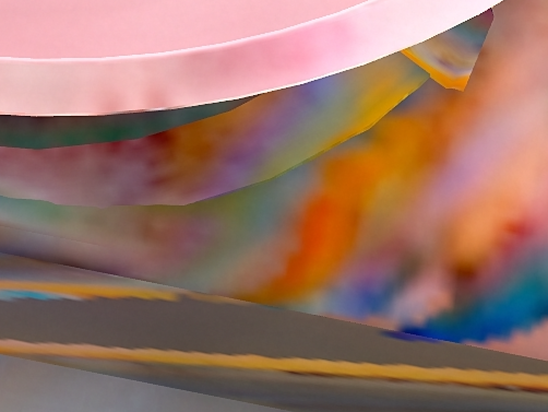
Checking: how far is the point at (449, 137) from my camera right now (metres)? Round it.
0.57 m
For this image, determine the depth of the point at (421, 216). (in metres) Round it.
0.56 m
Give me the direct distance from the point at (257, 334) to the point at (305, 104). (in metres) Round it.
0.05 m
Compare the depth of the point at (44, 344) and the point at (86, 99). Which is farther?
The point at (44, 344)
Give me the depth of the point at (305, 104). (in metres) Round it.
0.57 m
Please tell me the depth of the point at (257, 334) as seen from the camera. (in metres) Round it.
0.58 m
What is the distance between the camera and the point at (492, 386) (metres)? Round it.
0.58 m
